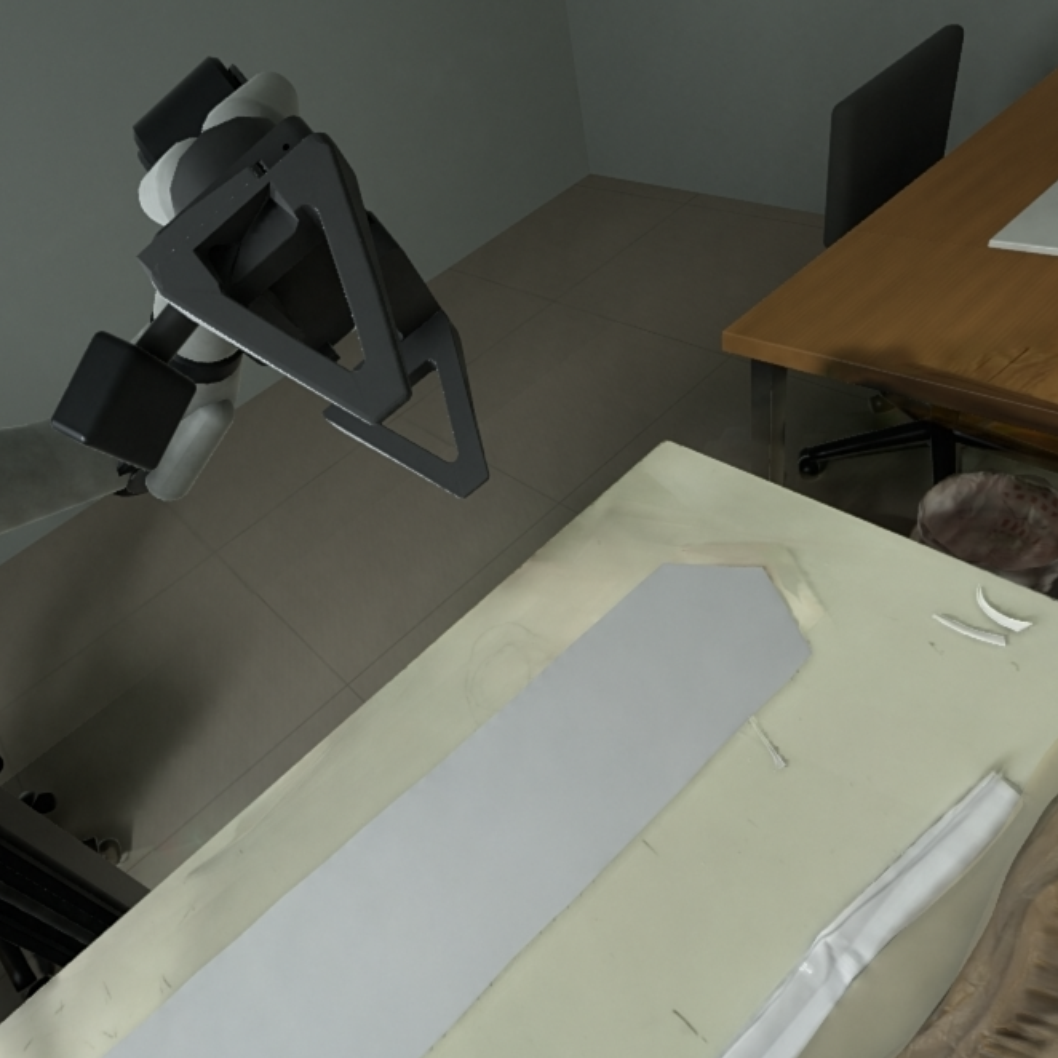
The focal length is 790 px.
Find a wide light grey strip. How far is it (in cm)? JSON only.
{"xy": [469, 830], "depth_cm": 58.5}
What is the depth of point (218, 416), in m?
0.579
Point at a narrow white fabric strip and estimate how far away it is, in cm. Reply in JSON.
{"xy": [969, 831], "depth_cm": 49.5}
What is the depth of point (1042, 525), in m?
1.472
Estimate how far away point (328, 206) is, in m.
0.224
